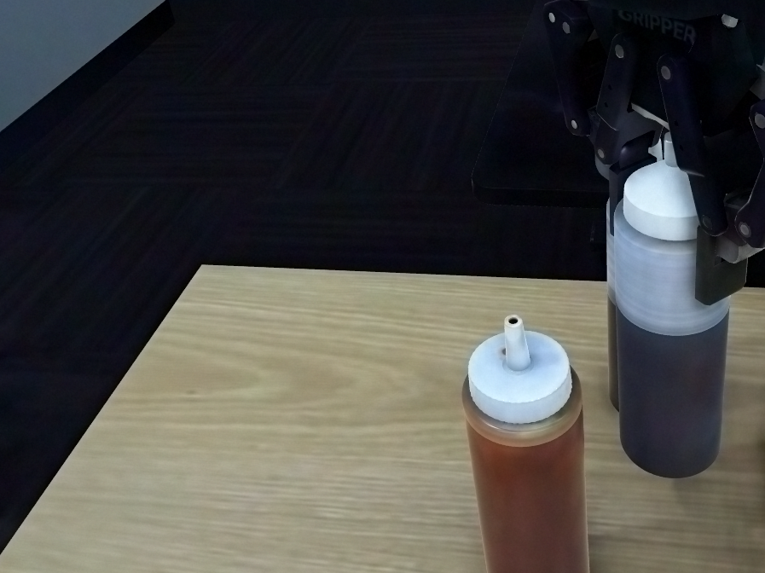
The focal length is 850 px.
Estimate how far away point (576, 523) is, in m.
0.362
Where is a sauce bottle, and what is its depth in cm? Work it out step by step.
Location: (674, 329)
Endpoints: (616, 338), (727, 336)
Apparent size = √((727 - 616)² + (338 - 336)²) = 111 px
True size ≈ 4.7 cm
Depth = focal length · true size / apparent size = 850 · 4.7 / 111 = 36.0 cm
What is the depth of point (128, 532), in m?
0.470
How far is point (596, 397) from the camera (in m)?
0.515
